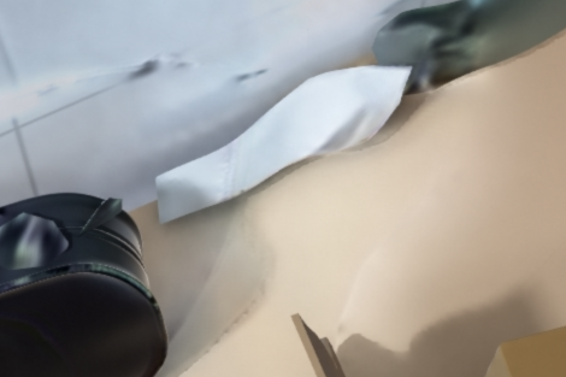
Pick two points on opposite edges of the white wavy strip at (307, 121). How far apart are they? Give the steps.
True size ~ 18.5 cm
Opposite edges: (156, 186), (406, 80)
Size in the image = sqrt((406 - 156)**2 + (186 - 80)**2) = 272 px
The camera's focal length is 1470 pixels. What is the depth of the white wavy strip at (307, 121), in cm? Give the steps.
Distance from the camera = focal length * true size / size in the image = 1470 * 18.5 / 272 = 100.0 cm
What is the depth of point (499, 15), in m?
1.011
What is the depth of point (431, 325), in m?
0.974
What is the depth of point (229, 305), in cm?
98.7
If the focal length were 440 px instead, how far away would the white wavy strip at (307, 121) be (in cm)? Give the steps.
Distance from the camera = focal length * true size / size in the image = 440 * 18.5 / 272 = 29.9 cm
